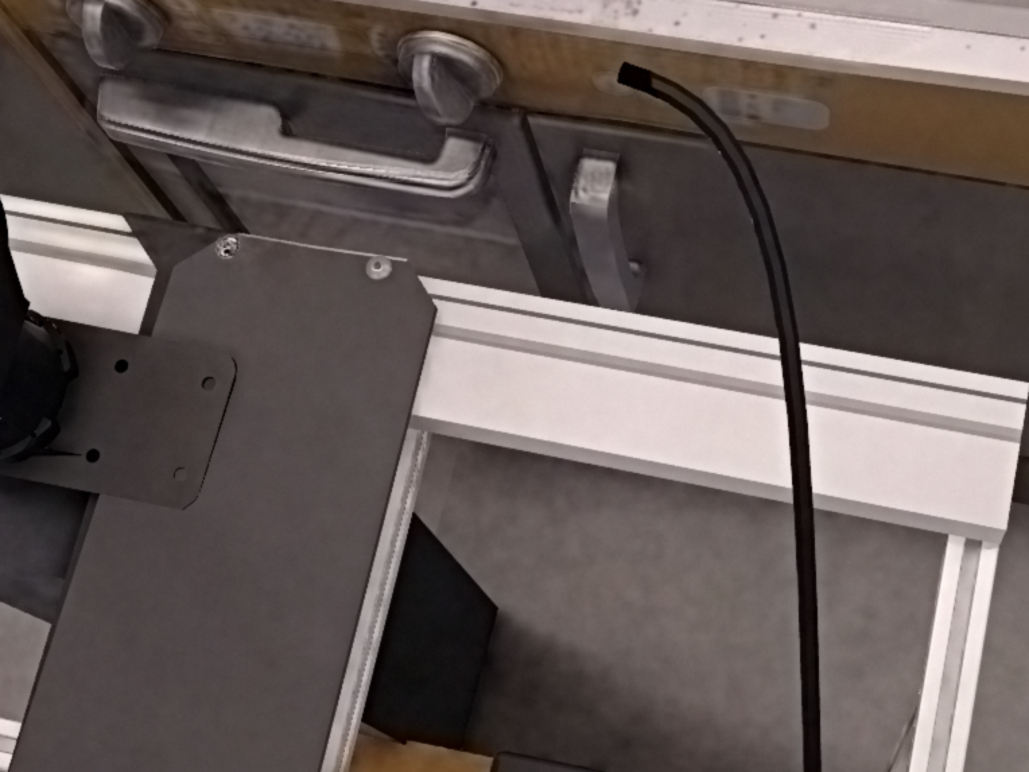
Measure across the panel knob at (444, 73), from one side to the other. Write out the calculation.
Actual span: about 3.6 cm
Opposite edges: (417, 99), (469, 51)
Span in the image = sqrt((469 - 417)^2 + (99 - 51)^2) = 71 px
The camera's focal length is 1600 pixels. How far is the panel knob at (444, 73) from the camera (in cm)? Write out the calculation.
Depth = focal length * actual span / span in the image = 1600 * 3.6 / 71 = 81.1 cm
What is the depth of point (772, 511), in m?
1.322
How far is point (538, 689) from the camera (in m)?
1.318
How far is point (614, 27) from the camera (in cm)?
75.9
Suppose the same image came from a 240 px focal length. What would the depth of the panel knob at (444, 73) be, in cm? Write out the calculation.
Depth = focal length * actual span / span in the image = 240 * 3.6 / 71 = 12.2 cm
